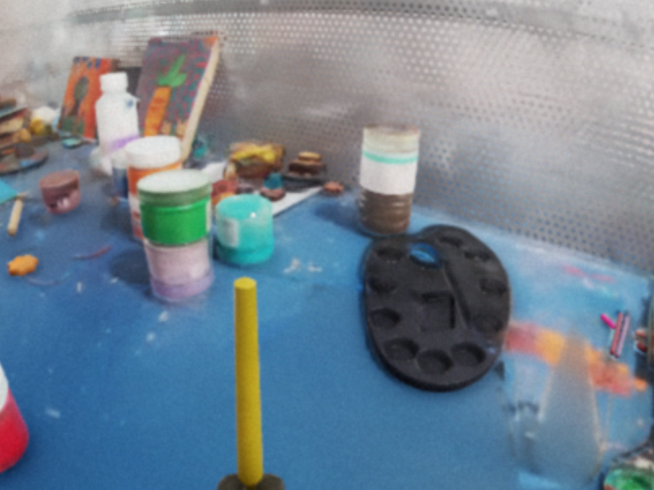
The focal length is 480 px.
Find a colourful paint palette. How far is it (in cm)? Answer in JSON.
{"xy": [641, 484], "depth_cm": 20.2}
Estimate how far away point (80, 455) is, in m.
0.269
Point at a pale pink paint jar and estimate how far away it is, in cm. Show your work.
Position in the image: (192, 263)
Edges: (149, 269), (212, 261)
Apparent span = sqrt((212 - 149)^2 + (269 - 261)^2) = 64 px
Physical span ≈ 5.8 cm
Distance = focal length * physical span / apparent span = 480 * 5.8 / 64 = 43.5 cm
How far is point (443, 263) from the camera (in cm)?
45.6
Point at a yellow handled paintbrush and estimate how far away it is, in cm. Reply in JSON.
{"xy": [244, 317], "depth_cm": 6.8}
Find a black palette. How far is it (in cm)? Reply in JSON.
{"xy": [430, 331], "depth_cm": 35.9}
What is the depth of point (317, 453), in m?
0.273
